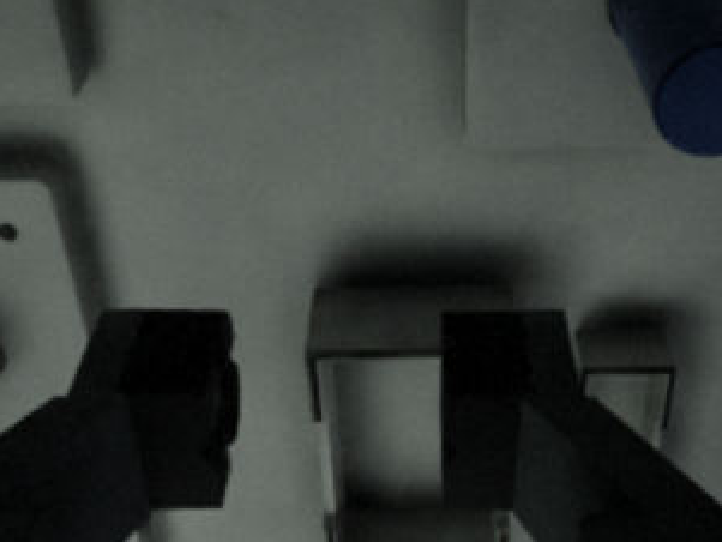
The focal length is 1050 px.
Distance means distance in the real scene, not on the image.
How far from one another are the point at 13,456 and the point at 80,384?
0.039 feet

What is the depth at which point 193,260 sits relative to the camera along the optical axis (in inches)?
8.15

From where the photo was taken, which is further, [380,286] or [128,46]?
[380,286]

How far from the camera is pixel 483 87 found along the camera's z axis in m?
0.168

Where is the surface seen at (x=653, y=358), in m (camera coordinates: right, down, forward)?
(0.057, 0.017, 0.203)

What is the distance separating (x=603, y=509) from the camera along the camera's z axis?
0.100 m

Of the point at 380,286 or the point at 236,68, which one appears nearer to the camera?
the point at 236,68

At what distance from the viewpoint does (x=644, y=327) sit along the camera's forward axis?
0.211m

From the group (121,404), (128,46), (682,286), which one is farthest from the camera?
(682,286)

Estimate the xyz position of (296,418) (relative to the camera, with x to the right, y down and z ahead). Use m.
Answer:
(-0.014, 0.032, 0.230)

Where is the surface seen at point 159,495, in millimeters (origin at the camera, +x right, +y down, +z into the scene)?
(-23, 25, 120)

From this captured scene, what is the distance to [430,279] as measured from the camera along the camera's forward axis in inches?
8.15

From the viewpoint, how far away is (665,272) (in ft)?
0.667

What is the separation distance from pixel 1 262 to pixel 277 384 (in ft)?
0.200

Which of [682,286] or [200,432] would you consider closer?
[200,432]

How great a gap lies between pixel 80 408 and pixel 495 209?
4.18 inches

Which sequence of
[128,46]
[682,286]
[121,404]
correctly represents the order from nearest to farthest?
1. [121,404]
2. [128,46]
3. [682,286]

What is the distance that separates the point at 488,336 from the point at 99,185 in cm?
10.5

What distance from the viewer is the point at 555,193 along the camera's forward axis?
19.4 centimetres

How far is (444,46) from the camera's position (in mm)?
179

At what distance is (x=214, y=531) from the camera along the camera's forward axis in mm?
252

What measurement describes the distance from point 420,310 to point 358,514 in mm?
66

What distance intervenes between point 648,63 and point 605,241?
7.0 cm
